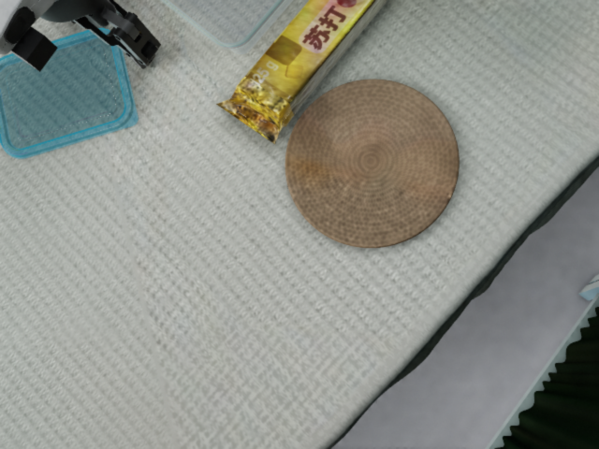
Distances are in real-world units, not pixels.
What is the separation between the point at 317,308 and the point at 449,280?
124mm

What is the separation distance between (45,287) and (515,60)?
50.4cm

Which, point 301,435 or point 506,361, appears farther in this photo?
point 506,361

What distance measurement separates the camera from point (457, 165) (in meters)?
0.71

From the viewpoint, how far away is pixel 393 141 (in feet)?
2.37

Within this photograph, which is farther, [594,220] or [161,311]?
[594,220]

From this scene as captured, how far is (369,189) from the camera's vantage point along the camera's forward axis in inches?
28.27

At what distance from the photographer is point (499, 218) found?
0.70m

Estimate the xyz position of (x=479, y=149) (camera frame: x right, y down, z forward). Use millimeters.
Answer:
(169, -71, 718)

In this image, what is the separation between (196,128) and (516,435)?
2.421 ft

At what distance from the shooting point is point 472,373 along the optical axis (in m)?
1.38

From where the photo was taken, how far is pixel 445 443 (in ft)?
4.47

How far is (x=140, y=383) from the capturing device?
721 mm

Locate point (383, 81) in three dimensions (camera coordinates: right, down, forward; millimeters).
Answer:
(80, -137, 734)

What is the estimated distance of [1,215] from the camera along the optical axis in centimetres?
76.7

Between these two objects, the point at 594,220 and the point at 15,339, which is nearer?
the point at 15,339

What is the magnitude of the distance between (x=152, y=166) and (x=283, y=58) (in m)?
0.17
